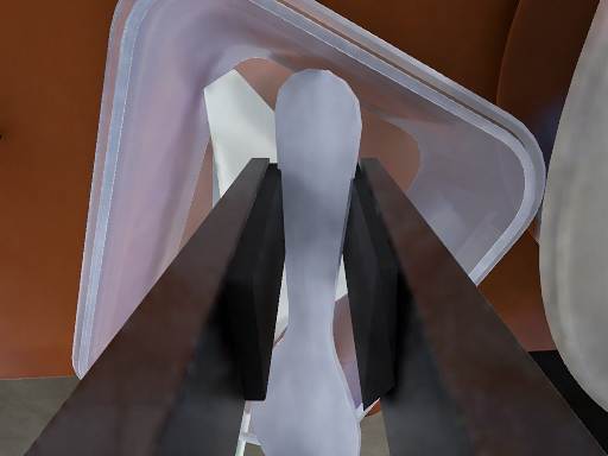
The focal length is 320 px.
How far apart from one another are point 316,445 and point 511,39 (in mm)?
175

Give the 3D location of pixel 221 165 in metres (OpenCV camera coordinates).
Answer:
(-0.037, -0.028, 0.142)

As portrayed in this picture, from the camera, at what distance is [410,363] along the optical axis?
32 mm

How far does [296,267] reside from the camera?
0.08 metres

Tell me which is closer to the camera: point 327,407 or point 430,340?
point 430,340

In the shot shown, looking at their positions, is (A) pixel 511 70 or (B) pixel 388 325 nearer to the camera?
(B) pixel 388 325

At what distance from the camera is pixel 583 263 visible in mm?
70

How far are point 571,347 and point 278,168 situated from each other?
0.09 metres

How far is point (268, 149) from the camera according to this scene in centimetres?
13.3

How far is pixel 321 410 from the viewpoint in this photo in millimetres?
128

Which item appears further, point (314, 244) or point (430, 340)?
point (314, 244)

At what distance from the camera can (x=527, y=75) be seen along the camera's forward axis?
0.10 m

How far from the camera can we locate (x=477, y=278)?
0.11 m

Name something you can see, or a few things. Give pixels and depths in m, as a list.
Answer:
- white utensil (321, 207): 0.068 m

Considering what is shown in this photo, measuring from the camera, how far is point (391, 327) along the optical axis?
36mm

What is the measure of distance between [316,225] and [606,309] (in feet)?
0.24

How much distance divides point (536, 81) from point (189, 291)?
118 mm

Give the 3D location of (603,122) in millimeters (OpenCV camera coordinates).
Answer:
(52, -18, 56)
